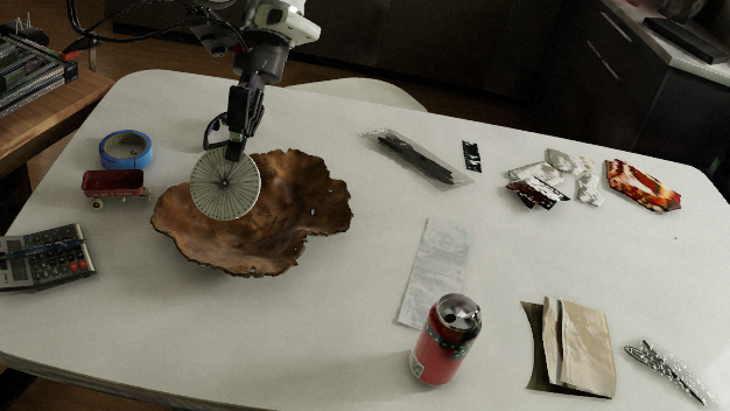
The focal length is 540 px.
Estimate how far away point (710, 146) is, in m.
1.865
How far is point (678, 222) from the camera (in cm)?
111.8
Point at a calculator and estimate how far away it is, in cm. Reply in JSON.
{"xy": [36, 269], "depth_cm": 60.0}
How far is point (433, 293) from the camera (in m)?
0.786
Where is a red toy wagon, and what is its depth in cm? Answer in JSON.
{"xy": [114, 185], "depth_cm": 75.8}
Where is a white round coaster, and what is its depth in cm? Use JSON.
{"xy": [234, 197], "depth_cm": 71.7}
